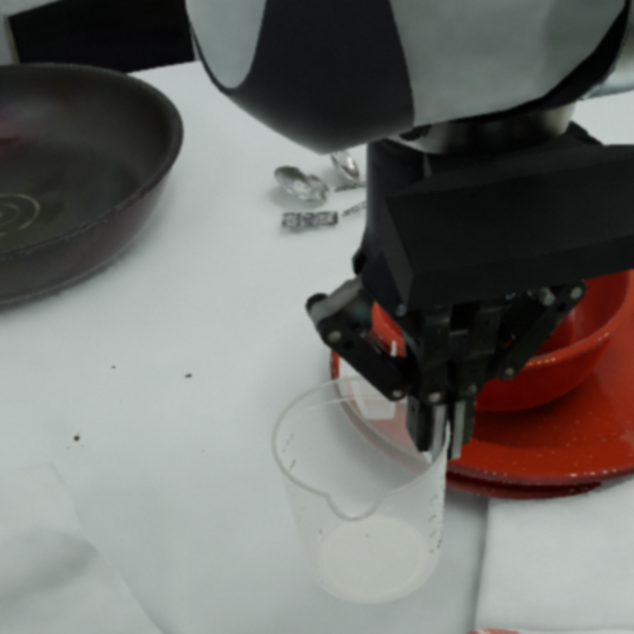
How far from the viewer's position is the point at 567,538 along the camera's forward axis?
72.1 cm

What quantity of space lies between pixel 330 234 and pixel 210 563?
340 mm

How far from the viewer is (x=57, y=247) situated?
95.0cm

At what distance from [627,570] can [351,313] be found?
0.730ft

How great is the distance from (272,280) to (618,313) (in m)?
0.289

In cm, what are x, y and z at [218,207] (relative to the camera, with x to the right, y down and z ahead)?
(-7.6, -8.5, 107.5)

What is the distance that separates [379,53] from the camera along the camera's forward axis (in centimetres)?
36.7

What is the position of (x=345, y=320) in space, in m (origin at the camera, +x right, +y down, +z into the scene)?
(0.012, 0.001, 0.586)

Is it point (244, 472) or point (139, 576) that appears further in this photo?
point (244, 472)

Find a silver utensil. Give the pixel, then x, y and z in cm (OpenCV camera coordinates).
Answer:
(285, 172), at (-2.5, -11.2, 107.7)

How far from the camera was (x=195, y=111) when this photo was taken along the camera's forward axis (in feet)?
3.982

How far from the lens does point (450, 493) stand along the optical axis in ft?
2.579

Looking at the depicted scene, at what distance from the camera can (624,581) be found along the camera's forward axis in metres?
0.688

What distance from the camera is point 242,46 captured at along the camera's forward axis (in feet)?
1.239

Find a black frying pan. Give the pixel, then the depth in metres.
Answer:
(9,157), 1.164 metres

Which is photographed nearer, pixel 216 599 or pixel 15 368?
pixel 216 599

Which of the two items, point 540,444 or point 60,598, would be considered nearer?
point 60,598

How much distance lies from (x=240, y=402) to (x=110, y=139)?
1.203ft

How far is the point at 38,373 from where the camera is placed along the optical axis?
91.9 cm
